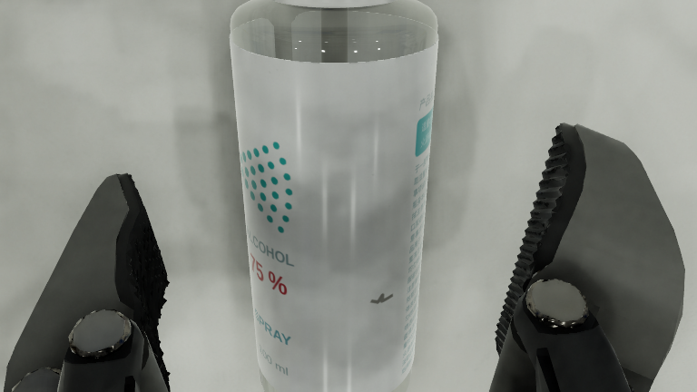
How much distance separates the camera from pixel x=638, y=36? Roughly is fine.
14 cm

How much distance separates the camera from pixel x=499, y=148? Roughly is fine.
16 cm

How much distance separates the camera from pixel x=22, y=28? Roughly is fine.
13 cm

